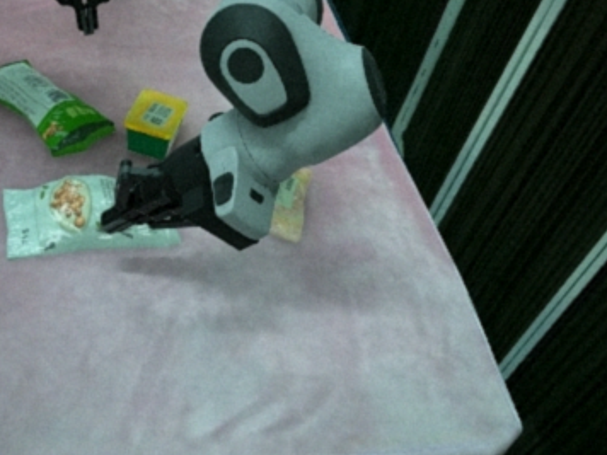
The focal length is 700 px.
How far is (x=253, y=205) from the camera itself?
0.670 m

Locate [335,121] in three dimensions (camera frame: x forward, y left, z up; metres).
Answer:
(0.632, -0.028, 0.095)

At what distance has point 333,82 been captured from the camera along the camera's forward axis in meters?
0.618

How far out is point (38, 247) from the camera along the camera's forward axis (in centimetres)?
82.7

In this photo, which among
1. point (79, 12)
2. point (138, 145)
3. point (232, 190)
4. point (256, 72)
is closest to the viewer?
point (256, 72)

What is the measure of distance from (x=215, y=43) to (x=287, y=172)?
0.148 meters

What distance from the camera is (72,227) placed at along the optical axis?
2.765 feet

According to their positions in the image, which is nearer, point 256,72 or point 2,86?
point 256,72

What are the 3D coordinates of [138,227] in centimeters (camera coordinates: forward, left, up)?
(87.3, 20.7, 0.0)

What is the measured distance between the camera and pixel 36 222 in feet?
2.760

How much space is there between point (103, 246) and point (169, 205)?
0.514 ft

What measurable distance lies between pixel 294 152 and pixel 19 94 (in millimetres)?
530

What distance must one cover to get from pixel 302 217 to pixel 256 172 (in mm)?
320

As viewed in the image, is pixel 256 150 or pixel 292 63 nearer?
pixel 292 63

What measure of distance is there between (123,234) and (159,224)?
4.13 inches

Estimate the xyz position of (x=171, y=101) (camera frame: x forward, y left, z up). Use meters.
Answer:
(1.017, 0.193, 0.184)

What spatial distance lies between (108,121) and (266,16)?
48.8 cm

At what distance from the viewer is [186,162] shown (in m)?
0.696

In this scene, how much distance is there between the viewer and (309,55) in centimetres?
60.9

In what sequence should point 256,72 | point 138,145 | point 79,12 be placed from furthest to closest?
point 138,145
point 79,12
point 256,72

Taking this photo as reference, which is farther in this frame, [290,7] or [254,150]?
[254,150]

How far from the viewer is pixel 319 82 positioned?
61.8 centimetres

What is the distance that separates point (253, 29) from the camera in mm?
585
